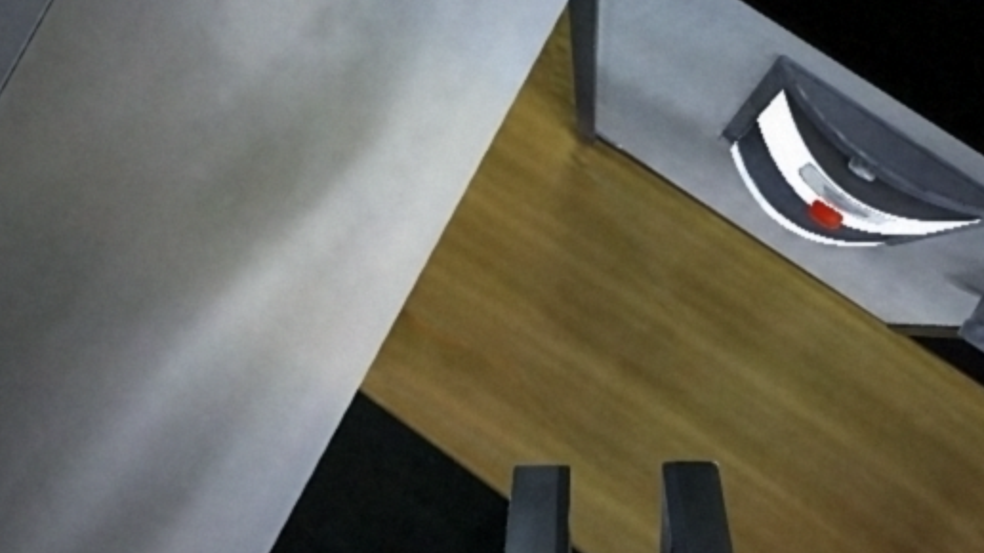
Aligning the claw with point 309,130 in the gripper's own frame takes 50 mm to the left and 28 mm up.
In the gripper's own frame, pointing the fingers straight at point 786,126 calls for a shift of 74 mm to the right and 66 mm down.
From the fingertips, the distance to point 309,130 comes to 87 mm.
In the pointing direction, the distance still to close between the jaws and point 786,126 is 324 mm.
